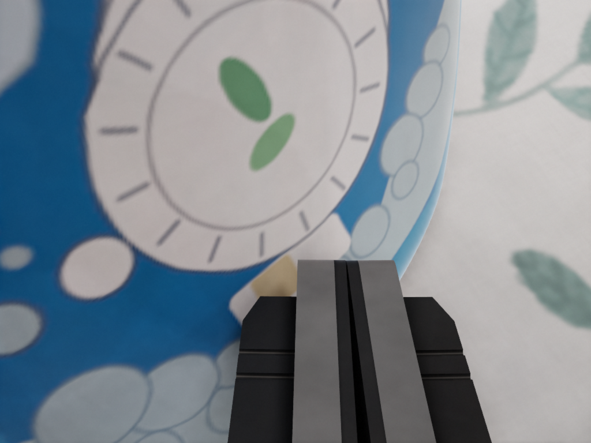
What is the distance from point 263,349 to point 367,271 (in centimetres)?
1.8

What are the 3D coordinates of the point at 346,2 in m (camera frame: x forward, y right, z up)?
(0.087, 0.006, 0.027)

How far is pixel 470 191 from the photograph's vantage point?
0.184 metres

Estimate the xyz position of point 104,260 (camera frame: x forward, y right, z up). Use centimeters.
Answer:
(7.6, -2.1, -0.4)

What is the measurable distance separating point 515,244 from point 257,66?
115 mm

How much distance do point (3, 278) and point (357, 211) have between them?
0.061 meters

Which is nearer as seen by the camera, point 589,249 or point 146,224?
point 146,224

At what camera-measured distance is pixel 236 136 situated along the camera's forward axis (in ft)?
0.272

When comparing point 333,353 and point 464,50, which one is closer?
point 333,353

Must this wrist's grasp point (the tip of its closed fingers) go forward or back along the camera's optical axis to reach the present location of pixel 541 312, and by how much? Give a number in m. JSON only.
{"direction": "forward", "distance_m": 0.068}

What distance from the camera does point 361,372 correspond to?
0.262 ft

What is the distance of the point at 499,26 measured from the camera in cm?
21.1

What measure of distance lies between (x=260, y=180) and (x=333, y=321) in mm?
20

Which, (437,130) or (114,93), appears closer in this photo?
(114,93)

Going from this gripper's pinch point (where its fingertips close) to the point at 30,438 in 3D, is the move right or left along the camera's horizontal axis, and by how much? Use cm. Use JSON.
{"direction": "left", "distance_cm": 3.8}

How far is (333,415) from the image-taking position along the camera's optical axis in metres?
0.075

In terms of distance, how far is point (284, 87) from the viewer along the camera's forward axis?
0.281ft

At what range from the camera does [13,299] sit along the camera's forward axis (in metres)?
0.070

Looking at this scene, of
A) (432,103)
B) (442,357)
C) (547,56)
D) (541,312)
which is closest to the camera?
(442,357)

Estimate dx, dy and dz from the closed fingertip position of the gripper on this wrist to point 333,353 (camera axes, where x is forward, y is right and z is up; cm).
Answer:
(-1.8, -0.3, 0.1)

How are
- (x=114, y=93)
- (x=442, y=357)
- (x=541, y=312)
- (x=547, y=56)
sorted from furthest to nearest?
(x=547, y=56), (x=541, y=312), (x=442, y=357), (x=114, y=93)

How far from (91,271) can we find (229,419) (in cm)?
4.4

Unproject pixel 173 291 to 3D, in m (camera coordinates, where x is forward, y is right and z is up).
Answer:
(0.087, -0.015, -0.009)

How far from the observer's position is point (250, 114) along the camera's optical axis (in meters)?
0.083

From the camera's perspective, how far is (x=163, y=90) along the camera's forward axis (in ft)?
0.232

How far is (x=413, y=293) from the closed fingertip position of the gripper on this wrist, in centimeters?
7.4

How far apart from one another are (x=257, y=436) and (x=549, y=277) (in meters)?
0.116
